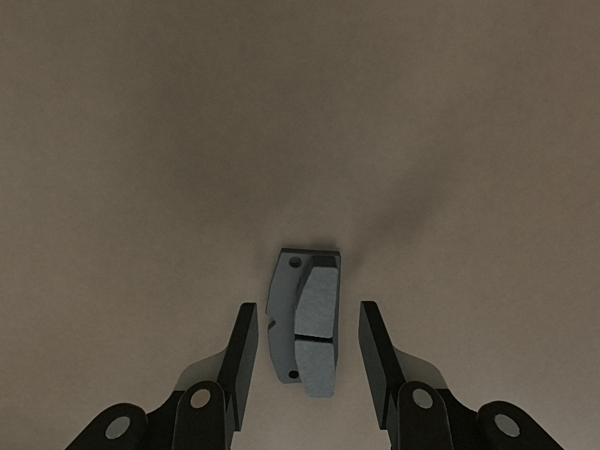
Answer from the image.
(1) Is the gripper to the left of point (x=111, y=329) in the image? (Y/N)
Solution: N
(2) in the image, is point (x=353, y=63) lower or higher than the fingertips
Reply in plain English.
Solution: In the image, point (x=353, y=63) appears higher than the fingertips.
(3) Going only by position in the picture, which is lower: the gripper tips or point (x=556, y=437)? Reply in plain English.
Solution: Point (x=556, y=437) is lower in the picture.
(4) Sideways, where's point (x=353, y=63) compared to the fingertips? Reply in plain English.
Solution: Compared with the fingertips, point (x=353, y=63) sits off to the side by 20 mm to the right.
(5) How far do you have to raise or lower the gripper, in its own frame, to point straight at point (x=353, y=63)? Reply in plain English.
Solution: The gripper's vertical error to point (x=353, y=63), expressed in its own frame, is 106 mm up.
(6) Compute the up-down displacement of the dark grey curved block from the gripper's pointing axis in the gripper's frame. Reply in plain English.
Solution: In the wrist view, the vertical jog that puts the tool tip in line with the dark grey curved block is 30 mm down.
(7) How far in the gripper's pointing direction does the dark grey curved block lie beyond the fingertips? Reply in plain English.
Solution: The fingertips would draw even with the dark grey curved block after a forward move of 13 mm.
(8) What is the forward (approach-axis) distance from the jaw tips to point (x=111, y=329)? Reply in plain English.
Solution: Looking down the gripper's axis, the fingertips are behind point (x=111, y=329) by 29 mm.
